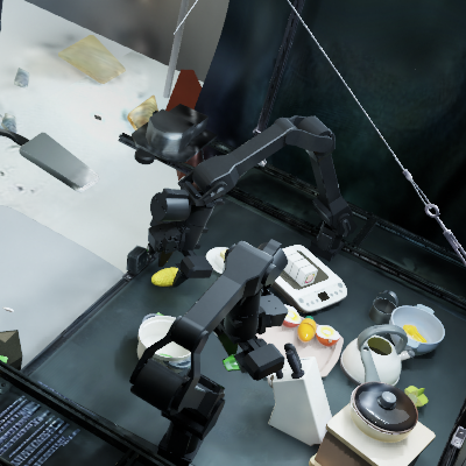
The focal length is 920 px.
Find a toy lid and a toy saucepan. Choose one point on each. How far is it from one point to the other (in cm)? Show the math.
Toy lid: pixel (368, 404), depth ≈ 160.0 cm
Toy saucepan: pixel (365, 426), depth ≈ 158.3 cm
Gap in the image plane ≈ 3.6 cm
Depth gap = 160.0 - 158.3 = 1.7 cm
Straight-line distance = √(gap in the image plane² + depth gap²) = √(3.6² + 1.7²) = 4.0 cm
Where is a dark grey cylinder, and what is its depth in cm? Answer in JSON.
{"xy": [378, 317], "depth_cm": 203.0}
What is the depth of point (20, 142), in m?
2.541
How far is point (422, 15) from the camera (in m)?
2.092
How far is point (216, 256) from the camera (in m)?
2.061
